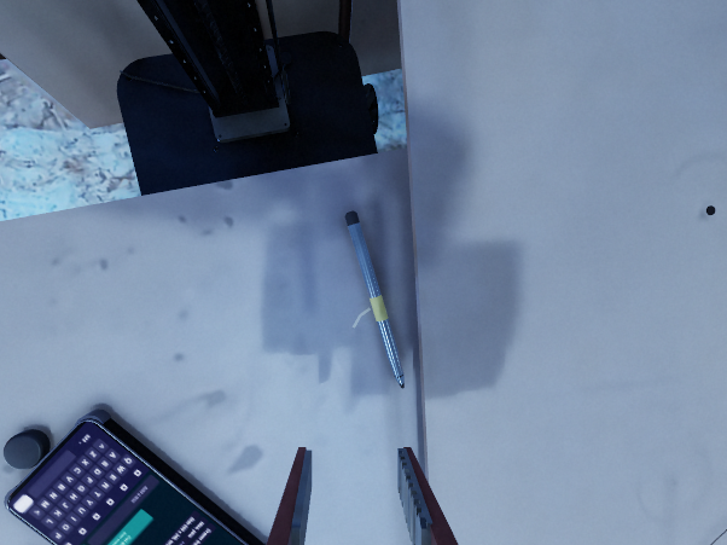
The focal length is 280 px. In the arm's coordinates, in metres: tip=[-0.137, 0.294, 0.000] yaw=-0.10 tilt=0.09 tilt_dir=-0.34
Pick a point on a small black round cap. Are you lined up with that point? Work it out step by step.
Small black round cap: at (19, 454)
Going straight down, the gripper lands at: (342, 401)
Offset right in the picture ≈ -0.203 m
Offset up in the picture ≈ -0.020 m
Picture right, in the arm's axes = (cos(yaw), sin(yaw)) = (cos(-0.10), sin(-0.10)) = (0.995, -0.100)
Picture up, in the arm's axes = (-sin(yaw), cos(yaw)) = (0.100, 0.995)
Move = offset right × picture right + offset up × picture up = -0.203 × (0.995, -0.100) + (-0.020) × (0.100, 0.995) = (-0.204, 0.000) m
Target = tip + move = (-0.137, 0.294) + (-0.204, 0.000) = (-0.341, 0.294) m
Distance to move = √((-0.204)² + 0.000²) = 0.204 m
Lined up (within 0.02 m)? 0.204 ≥ 0.02, so no
